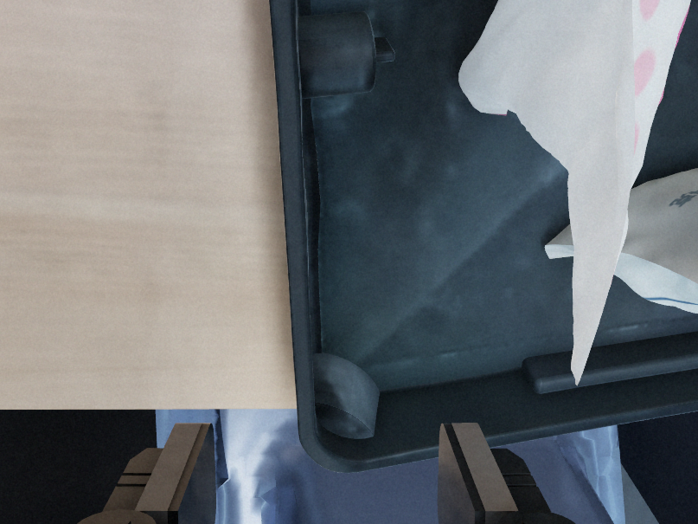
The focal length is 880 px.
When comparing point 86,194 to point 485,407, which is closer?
point 86,194

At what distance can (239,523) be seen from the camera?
54.0 centimetres

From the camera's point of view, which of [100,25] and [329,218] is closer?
[100,25]

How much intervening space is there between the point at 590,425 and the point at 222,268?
0.437ft

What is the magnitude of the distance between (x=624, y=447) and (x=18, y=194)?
0.55 meters

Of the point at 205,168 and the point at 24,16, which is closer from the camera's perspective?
the point at 24,16

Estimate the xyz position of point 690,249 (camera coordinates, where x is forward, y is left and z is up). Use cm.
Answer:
(23.7, -9.1, 0.3)

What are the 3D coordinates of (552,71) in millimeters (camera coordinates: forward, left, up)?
(189, -43, 40)

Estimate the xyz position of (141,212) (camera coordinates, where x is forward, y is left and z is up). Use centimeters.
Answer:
(25.6, 6.1, 1.4)

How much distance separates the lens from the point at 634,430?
667mm

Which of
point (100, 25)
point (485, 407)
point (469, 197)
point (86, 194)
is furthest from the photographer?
point (485, 407)

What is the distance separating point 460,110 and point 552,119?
70 millimetres

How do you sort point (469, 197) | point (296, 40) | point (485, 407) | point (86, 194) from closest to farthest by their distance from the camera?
point (296, 40) → point (86, 194) → point (469, 197) → point (485, 407)

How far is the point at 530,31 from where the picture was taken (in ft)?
0.65

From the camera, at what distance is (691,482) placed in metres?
0.60

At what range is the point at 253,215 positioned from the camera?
0.867 ft

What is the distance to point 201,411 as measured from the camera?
0.66m

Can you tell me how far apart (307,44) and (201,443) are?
0.11 m

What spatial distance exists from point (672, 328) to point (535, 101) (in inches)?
6.21

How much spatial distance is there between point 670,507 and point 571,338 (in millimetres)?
375

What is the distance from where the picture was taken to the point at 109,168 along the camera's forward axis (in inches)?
9.69

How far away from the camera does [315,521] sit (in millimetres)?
504

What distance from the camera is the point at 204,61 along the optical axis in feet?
0.77
